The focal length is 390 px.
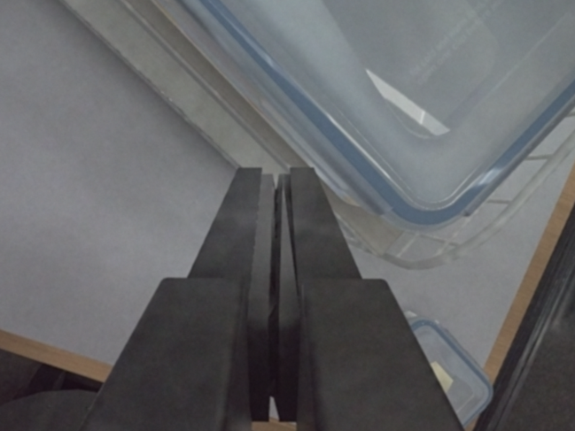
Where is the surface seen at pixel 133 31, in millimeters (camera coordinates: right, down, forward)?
(-137, -163, 340)

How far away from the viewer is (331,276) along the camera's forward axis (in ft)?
0.136

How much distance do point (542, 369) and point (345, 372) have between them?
57.51 inches

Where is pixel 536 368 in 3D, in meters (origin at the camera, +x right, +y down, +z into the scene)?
(0.739, 0.457, 1.186)

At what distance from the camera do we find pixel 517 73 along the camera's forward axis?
13.0 centimetres

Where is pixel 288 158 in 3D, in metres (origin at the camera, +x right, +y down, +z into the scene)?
(0.000, -0.027, 0.188)

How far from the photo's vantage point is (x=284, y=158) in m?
0.188

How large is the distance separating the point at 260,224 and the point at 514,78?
0.119 m

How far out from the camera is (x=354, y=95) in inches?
4.76

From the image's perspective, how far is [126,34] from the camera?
339 mm

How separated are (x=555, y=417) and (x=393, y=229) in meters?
1.404

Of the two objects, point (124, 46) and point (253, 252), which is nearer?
point (253, 252)

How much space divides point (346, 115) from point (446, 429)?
11.0cm

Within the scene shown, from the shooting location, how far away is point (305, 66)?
0.387 feet

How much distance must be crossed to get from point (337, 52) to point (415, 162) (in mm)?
42

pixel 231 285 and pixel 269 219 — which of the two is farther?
pixel 269 219

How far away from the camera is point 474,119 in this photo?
129 millimetres

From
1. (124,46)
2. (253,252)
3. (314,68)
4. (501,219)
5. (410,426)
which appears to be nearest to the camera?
(410,426)

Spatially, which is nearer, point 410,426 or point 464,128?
point 410,426

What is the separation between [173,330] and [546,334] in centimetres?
143.1

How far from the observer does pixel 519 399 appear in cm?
118.4

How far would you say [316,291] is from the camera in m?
0.031

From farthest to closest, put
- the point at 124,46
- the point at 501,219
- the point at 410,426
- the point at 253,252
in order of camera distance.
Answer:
the point at 124,46
the point at 501,219
the point at 253,252
the point at 410,426
